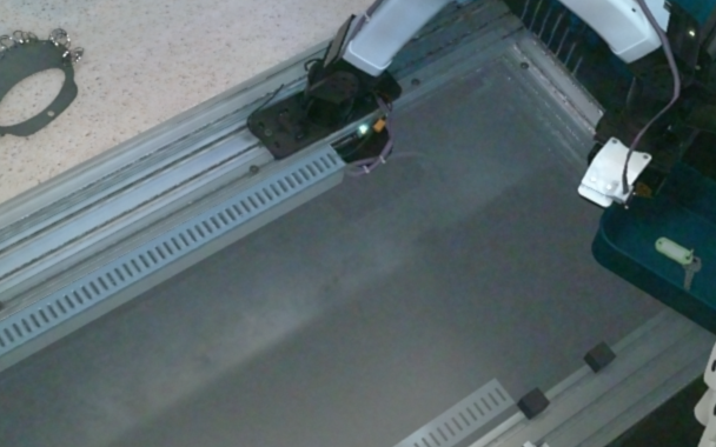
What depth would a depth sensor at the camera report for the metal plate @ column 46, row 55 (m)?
Around 1.58 meters.
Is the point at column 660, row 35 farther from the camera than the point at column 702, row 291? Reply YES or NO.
NO
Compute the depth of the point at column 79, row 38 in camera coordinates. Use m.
Around 1.60 meters.
